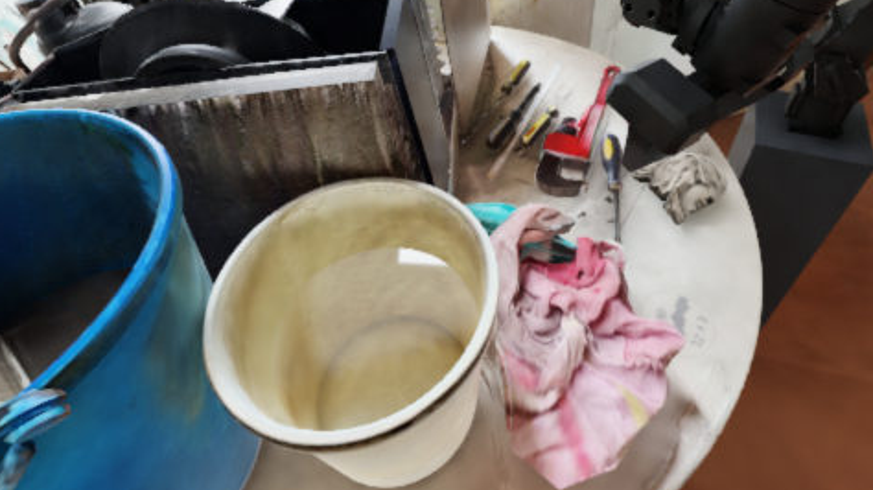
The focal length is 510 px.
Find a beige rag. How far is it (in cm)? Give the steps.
Position in the image: (686, 174)
Endpoints: (658, 196), (711, 160)
Span in pixels = √((711 - 658)² + (196 - 160)²) = 64 px
True span ≈ 7.5 cm
Distance from the camera = focal length × true span / span in pixels = 510 × 7.5 / 64 = 59.8 cm
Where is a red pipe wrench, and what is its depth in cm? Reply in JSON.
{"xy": [571, 137], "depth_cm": 68.3}
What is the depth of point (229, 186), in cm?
43.2
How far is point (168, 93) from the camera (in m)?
0.387
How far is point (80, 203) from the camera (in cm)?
41.1
